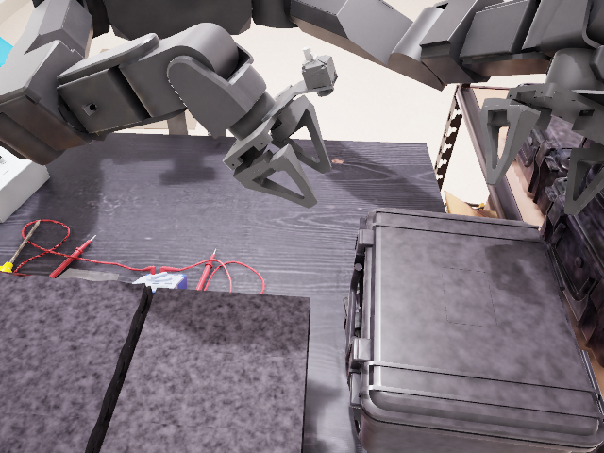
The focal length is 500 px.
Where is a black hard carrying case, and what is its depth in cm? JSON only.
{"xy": [448, 348], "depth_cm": 46.3}
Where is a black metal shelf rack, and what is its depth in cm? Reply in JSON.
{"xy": [458, 117], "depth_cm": 122.9}
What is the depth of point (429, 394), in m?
0.43
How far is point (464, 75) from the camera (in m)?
0.68
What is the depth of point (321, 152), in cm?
56.5
